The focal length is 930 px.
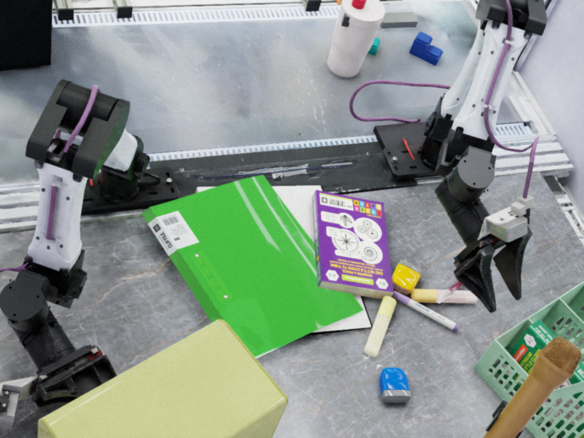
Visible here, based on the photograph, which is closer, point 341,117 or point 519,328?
point 519,328

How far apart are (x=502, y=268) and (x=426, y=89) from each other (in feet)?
1.90

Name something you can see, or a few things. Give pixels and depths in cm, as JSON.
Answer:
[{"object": "purple book", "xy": [368, 273], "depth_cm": 157.1}, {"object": "blue toy brick", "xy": [426, 52], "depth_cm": 198.1}, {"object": "green folder", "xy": [247, 262], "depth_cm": 152.9}, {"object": "brown microphone", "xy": [564, 360], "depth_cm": 114.3}, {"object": "white cylindrical container", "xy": [349, 40], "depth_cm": 181.9}]

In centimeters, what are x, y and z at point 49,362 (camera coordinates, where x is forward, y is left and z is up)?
(125.4, 32.7, -19.3)

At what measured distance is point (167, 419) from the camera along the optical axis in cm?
115.5

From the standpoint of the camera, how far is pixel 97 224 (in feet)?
5.07

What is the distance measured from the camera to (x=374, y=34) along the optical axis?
1.82 metres

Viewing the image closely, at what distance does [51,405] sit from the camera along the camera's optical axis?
126.5cm

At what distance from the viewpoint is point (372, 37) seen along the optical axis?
5.988 feet

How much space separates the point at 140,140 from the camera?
1.46m

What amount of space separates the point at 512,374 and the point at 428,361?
137 mm

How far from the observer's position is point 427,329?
155.8 cm

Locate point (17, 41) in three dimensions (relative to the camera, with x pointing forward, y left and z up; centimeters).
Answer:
(166.9, 49.1, 31.8)

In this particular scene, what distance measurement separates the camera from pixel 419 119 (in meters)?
1.84

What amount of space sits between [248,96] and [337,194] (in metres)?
0.28

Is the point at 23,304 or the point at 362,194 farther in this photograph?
the point at 362,194

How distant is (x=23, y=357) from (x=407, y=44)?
108.2cm
